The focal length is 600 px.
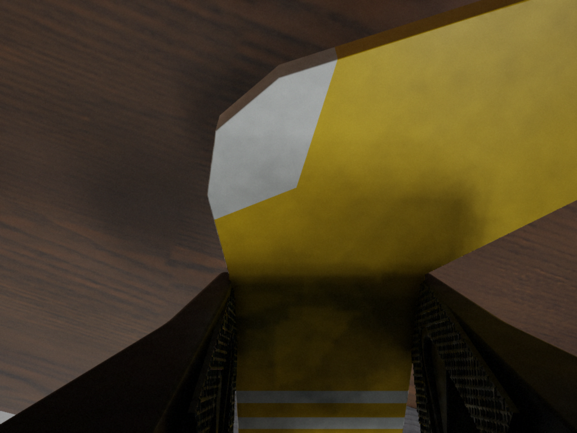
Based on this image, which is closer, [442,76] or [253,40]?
[442,76]

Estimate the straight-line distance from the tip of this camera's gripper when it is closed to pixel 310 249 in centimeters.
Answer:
1.9

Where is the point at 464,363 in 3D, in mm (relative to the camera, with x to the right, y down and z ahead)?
(27, 23, 92)

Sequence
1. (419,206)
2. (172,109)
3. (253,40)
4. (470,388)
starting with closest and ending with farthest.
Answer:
(470,388), (419,206), (253,40), (172,109)

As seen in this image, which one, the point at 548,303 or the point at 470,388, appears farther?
the point at 548,303

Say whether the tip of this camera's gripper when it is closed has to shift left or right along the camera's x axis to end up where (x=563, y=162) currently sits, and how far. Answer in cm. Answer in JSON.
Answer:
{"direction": "right", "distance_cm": 4.2}

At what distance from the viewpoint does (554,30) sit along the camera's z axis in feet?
0.32

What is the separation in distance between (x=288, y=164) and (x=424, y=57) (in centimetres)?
3.0

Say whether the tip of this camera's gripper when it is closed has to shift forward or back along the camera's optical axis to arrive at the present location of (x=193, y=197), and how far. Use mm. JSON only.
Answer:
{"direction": "forward", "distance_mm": 161}

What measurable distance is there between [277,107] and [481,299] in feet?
0.84

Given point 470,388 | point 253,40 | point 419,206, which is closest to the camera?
point 470,388

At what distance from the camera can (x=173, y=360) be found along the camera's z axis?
0.268ft

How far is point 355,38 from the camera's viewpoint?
215 mm

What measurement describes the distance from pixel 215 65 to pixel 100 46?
0.149ft

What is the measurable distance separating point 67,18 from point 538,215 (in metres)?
0.19

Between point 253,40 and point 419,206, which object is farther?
point 253,40

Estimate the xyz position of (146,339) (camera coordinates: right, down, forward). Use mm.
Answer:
(-21, 18, 89)

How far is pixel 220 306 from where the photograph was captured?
106 mm

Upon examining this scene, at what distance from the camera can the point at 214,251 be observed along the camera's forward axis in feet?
1.07

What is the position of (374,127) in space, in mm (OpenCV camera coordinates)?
(15, -16, 105)

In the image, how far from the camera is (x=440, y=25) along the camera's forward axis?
97mm

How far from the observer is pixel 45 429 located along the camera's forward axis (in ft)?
0.21

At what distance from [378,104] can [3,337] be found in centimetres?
42.8

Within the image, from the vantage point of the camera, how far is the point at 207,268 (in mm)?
340

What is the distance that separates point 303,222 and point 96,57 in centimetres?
15.9

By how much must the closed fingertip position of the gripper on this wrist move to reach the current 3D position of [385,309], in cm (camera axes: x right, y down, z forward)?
(1.3, 0.2, -0.8)

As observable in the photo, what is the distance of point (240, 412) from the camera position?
0.14 metres
